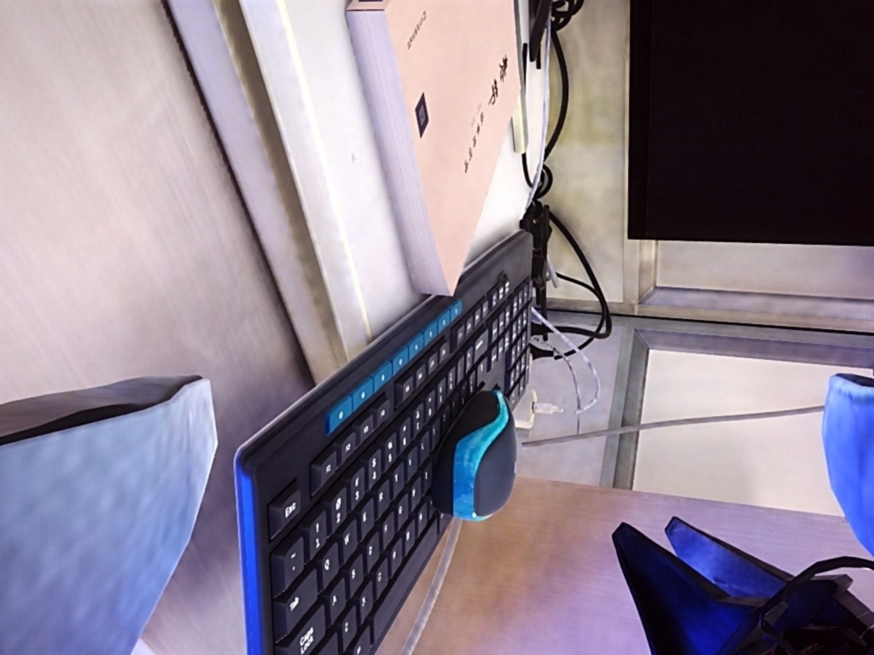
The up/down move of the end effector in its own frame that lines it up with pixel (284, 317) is 10.5 cm down.
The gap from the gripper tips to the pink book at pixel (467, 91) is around 37.4 cm.
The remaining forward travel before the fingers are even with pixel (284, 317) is 31.4 cm.
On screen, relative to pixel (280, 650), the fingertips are higher.
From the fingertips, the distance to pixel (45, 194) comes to 21.9 cm.
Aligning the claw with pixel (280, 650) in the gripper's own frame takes 6.7 cm left and 16.4 cm down.
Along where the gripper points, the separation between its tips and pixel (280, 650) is 13.4 cm.
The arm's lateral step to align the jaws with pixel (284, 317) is 9.2 cm left.
